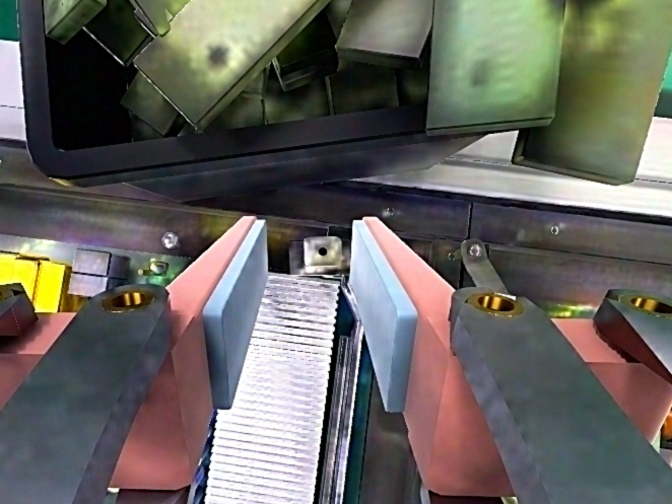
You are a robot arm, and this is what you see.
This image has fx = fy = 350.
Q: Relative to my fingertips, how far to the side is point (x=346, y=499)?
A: right by 2.2 cm
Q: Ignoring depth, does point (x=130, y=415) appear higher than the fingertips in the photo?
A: no
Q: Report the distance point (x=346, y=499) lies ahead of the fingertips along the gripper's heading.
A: 2.6 cm
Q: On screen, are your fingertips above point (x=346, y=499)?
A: yes
